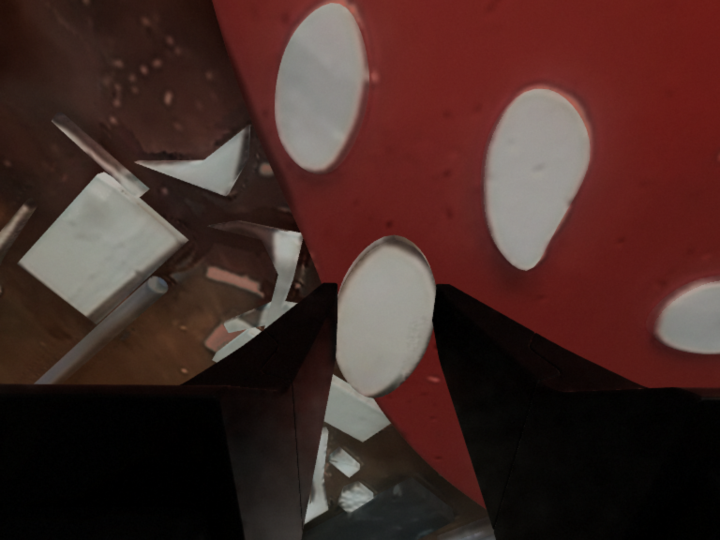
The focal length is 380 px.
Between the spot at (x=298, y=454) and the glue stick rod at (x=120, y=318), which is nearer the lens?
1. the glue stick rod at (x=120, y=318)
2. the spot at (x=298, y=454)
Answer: 2
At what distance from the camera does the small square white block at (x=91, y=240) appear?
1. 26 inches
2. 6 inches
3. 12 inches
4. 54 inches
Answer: 2
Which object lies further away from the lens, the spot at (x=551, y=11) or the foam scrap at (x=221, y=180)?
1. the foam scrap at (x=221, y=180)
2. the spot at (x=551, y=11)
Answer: 1
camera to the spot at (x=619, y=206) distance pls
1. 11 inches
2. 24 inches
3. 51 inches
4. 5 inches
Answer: 4
